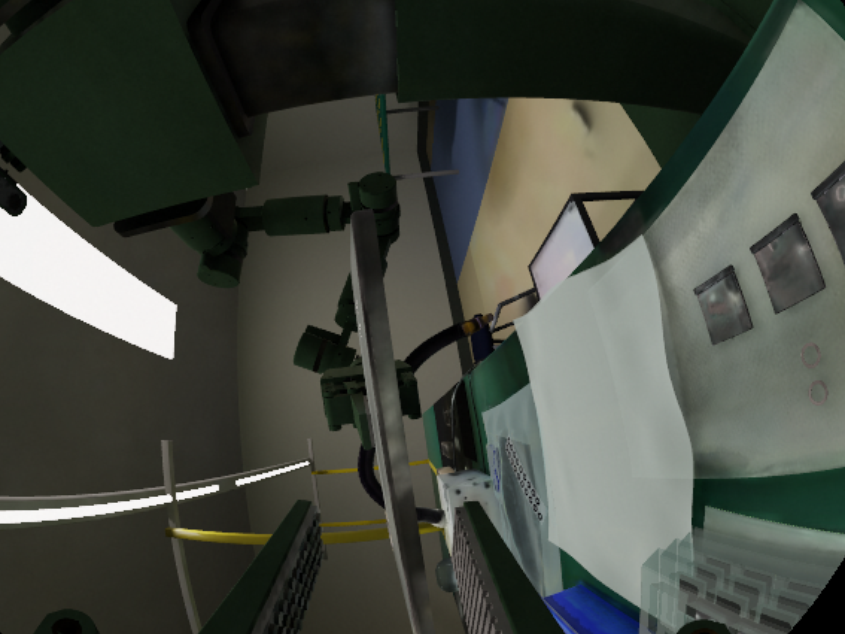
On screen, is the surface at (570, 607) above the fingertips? No.
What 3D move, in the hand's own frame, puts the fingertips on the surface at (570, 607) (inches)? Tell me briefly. You'd move 5.8 in right, 7.2 in down and 4.5 in forward.
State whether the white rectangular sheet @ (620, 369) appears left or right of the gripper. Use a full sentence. To reach the white rectangular sheet @ (620, 369), the hand has to go right.
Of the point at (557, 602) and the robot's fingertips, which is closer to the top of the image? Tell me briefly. The robot's fingertips are closer to the top edge than the point at (557, 602).
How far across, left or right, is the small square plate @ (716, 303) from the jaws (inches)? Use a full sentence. The side offset from the fingertips to the small square plate @ (716, 303) works out to 5.6 in right.
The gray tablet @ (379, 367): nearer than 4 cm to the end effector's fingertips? no
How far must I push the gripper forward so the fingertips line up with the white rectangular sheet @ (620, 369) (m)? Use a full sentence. For the fingertips to be even with the white rectangular sheet @ (620, 369), the arm must advance 0.093 m.
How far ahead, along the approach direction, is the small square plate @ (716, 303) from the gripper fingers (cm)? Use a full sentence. Looking down the gripper's axis, the fingertips are behind the small square plate @ (716, 303) by 1.3 cm.
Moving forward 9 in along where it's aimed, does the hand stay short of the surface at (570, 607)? no
